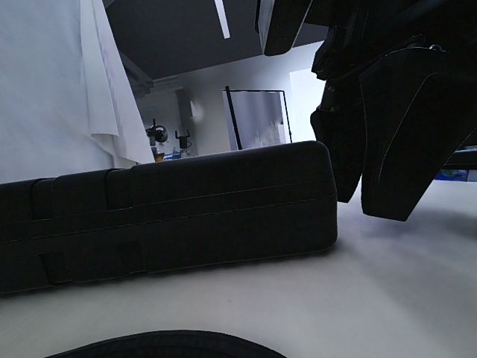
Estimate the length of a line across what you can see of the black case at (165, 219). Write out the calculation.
Physical span ≈ 5.4 cm
Endpoints: (157, 161), (172, 269)
Span in pixels = sqrt((172 - 157)^2 + (269 - 161)^2) = 109 px
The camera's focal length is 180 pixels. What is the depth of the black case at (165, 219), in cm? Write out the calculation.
Depth = focal length * physical span / span in pixels = 180 * 5.4 / 109 = 8.9 cm
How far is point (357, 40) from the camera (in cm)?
9.8
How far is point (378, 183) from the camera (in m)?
0.09
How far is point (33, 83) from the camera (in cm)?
42.6
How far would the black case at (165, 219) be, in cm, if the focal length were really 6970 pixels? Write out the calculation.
Depth = focal length * physical span / span in pixels = 6970 * 5.4 / 109 = 345.3 cm
